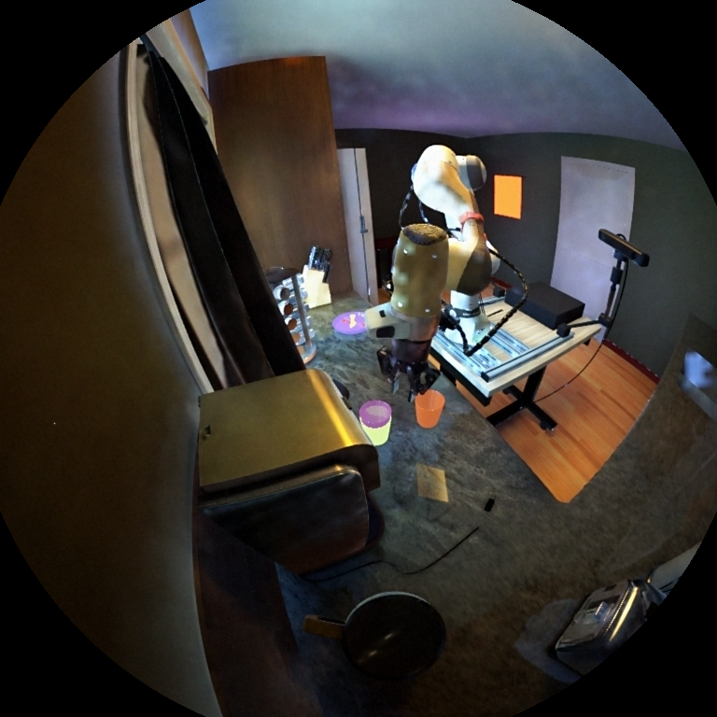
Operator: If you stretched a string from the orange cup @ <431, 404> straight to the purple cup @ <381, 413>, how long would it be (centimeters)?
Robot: 15.0 centimeters
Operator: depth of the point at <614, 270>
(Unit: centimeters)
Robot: 37.5 centimeters
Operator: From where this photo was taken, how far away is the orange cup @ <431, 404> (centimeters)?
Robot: 71.7 centimeters
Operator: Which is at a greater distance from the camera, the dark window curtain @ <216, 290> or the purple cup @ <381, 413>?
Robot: the purple cup
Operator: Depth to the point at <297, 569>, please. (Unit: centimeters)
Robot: 37.6 centimeters
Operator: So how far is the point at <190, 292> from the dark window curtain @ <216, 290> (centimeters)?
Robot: 9.6 centimeters
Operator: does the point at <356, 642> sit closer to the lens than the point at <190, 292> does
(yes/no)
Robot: yes
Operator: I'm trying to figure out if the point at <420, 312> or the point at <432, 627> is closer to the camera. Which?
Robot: the point at <432, 627>
